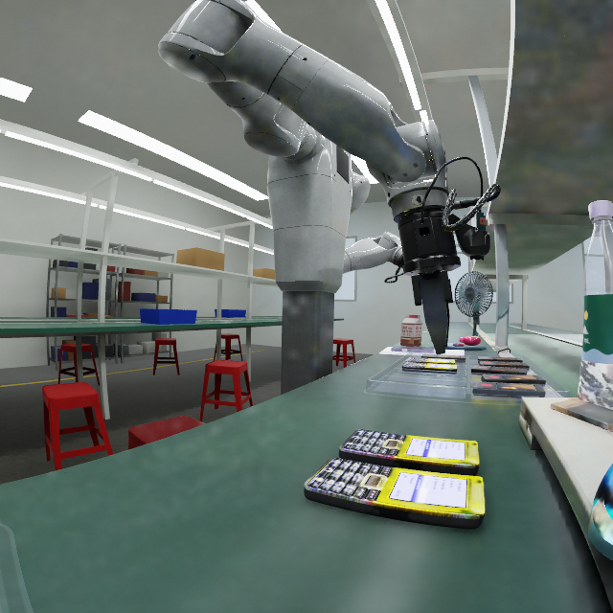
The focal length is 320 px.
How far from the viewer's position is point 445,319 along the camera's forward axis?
311 millimetres

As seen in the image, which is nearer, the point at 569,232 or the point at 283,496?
the point at 283,496

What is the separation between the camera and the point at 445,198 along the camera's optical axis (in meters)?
0.345

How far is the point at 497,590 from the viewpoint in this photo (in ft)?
0.298

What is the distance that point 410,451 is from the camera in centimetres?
25.0

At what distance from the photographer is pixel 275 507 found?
0.188m

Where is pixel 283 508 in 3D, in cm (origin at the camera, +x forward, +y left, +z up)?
(18.8, 1.6, -13.9)

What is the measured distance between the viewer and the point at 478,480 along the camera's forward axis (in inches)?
7.32

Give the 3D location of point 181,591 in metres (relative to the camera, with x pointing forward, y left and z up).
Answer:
(0.100, 0.060, -0.137)

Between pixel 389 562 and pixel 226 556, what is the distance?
8.9cm

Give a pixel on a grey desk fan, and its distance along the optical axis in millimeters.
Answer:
(469, 288), 1145 millimeters

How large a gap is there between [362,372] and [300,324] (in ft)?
0.582

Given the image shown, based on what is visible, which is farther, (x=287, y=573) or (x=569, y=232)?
(x=569, y=232)

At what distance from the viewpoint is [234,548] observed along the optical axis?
14.1 cm

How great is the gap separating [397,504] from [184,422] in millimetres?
1087

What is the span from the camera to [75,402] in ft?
3.862

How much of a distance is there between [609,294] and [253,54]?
1.549 ft

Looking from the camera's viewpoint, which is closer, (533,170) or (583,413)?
(583,413)
